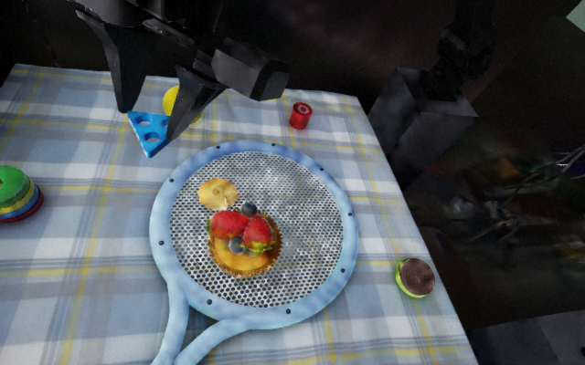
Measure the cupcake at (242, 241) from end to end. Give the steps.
Actual size ≈ 6.8 cm
Endpoints: (210, 252), (280, 230)
Size in the image = sqrt((280 - 210)^2 + (252 - 230)^2) = 73 px
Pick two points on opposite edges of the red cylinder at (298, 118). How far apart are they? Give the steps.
Actual size ≈ 4.0 cm
Endpoints: (296, 128), (304, 103)
Size in the image = sqrt((304 - 296)^2 + (128 - 103)^2) = 26 px
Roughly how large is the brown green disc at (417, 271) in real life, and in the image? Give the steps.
Actual size ≈ 4.3 cm
Endpoints: (417, 258), (417, 295)
Size in the image = 295 - 258 = 37 px
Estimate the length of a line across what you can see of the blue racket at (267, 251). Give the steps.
Actual size ≈ 20.9 cm
Endpoints: (152, 253), (357, 251)
Size in the image = sqrt((357 - 152)^2 + (253 - 251)^2) = 205 px
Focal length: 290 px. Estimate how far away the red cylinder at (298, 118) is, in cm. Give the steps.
Depth = focal length * actual size / size in the image = 290 * 4.0 / 26 = 44.6 cm
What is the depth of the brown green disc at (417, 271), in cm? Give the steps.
Depth = focal length * actual size / size in the image = 290 * 4.3 / 37 = 33.7 cm
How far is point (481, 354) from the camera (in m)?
0.416
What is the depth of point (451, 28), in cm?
47.7
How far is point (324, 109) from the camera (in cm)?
47.4
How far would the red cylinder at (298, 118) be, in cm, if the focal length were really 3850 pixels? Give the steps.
Depth = focal length * actual size / size in the image = 3850 * 4.0 / 26 = 592.3 cm
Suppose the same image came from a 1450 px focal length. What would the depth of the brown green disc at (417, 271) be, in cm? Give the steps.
Depth = focal length * actual size / size in the image = 1450 * 4.3 / 37 = 168.5 cm
